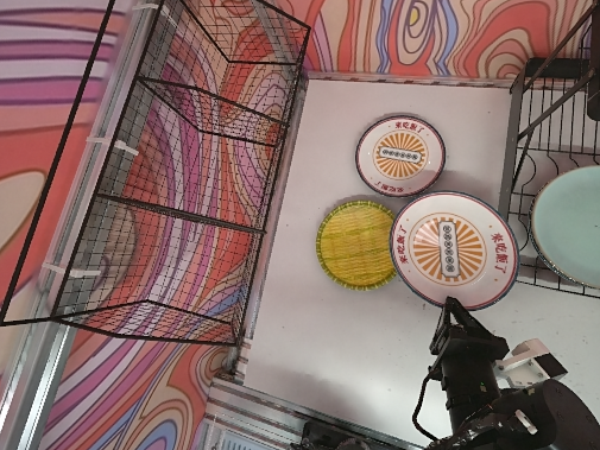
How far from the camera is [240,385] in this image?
60.1cm

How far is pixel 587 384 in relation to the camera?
1.417 ft

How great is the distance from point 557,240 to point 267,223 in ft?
1.865

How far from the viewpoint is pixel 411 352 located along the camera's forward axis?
514mm

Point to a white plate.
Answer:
[433,234]

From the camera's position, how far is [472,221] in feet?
1.498

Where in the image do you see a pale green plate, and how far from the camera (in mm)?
(586,211), 428 mm

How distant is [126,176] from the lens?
0.307 m

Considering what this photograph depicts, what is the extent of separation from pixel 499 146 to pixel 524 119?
7.4 cm

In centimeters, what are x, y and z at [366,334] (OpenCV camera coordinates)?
(13.3, 21.0, 54.1)

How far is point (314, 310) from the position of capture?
0.577 metres

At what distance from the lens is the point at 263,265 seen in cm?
64.5

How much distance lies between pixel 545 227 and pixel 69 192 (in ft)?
2.146

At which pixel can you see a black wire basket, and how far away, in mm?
(69,124), 243 mm

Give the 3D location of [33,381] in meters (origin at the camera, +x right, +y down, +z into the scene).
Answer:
(-0.228, 0.135, 0.267)

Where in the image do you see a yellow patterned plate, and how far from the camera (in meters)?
(355,262), 0.561 meters

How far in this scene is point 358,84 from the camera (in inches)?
24.81

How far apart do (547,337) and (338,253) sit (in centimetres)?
38.7

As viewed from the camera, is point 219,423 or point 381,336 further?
point 219,423

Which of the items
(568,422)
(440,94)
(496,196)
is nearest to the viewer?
(568,422)

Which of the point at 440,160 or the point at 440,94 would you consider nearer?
the point at 440,160
